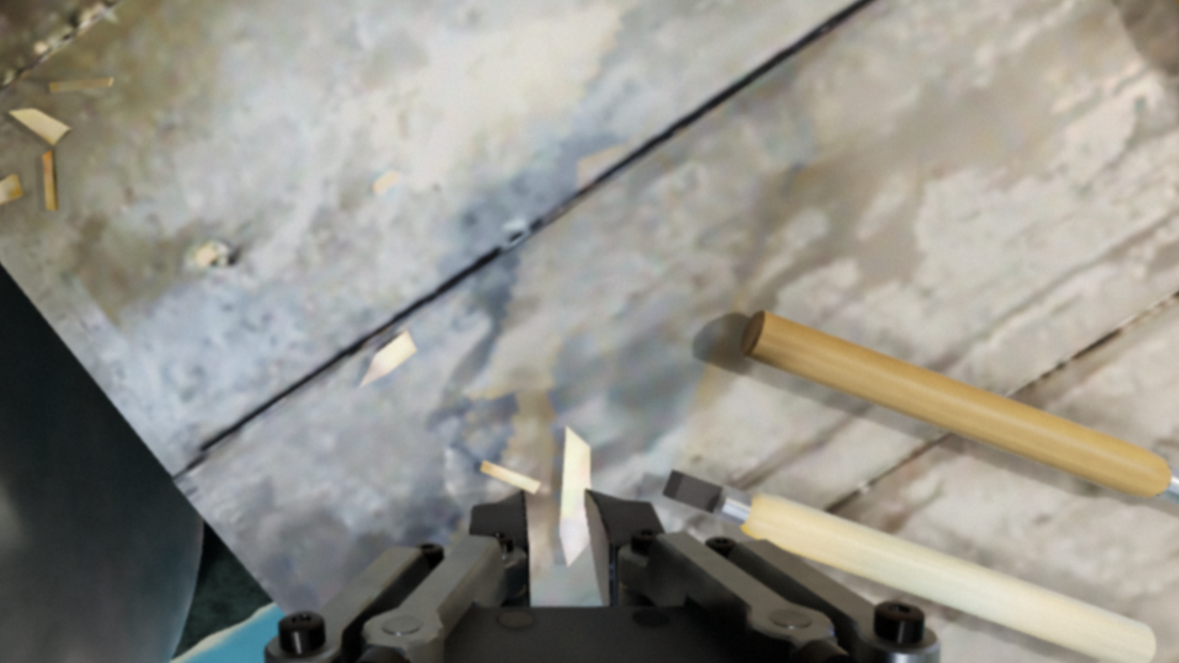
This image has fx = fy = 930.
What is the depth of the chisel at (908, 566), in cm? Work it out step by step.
Real size ≈ 12.7 cm
Edges: (666, 482), (1155, 652)
Apparent size = sqrt((1155 - 666)^2 + (652 - 482)^2) = 518 px
Depth = focal length * real size / apparent size = 930 * 12.7 / 518 = 22.8 cm
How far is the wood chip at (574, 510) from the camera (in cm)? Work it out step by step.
Real size ≈ 3.3 cm
Edges: (574, 433), (574, 558)
Apparent size = 558 - 433 = 125 px
Depth = focal length * real size / apparent size = 930 * 3.3 / 125 = 24.6 cm
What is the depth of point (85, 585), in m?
0.327
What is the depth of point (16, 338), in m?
0.321
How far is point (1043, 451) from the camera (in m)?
0.221
